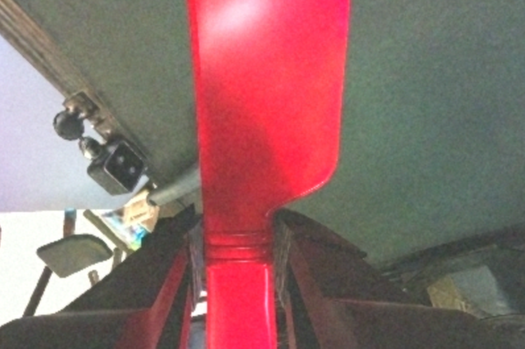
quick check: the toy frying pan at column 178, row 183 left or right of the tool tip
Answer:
Left.
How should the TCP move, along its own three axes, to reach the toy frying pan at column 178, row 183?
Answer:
6.7 cm to the left, 8.8 cm down and 23.3 cm forward.
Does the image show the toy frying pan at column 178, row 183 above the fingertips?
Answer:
Yes.
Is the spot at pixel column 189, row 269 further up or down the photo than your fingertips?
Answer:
Down.
